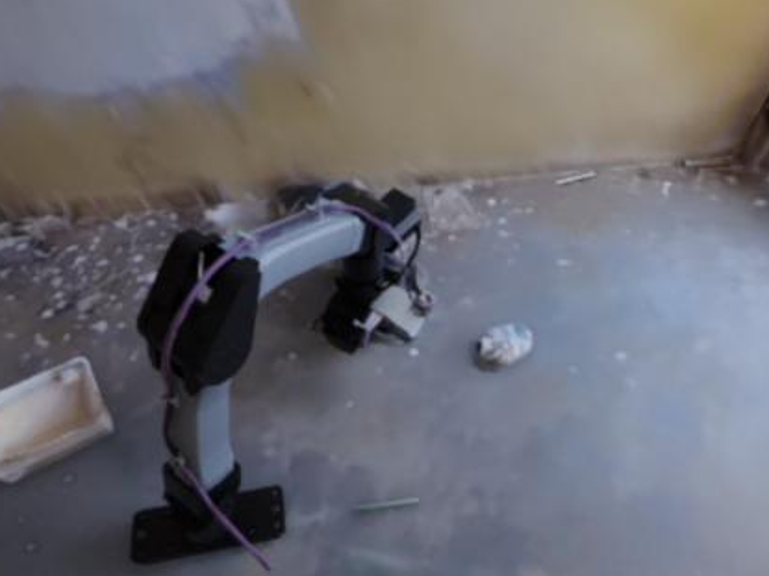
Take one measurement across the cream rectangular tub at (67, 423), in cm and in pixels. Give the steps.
True size: about 12.7 cm
Edge pixels: (16, 383), (51, 462)
Size in the image = sqrt((51 - 16)^2 + (462 - 383)^2) = 86 px
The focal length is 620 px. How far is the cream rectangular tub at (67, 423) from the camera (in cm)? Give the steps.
Depth = focal length * true size / size in the image = 620 * 12.7 / 86 = 91.6 cm
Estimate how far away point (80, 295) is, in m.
1.088
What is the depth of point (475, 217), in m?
1.279
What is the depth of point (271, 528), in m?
0.852
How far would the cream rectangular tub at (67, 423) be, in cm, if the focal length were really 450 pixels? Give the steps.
Depth = focal length * true size / size in the image = 450 * 12.7 / 86 = 66.5 cm
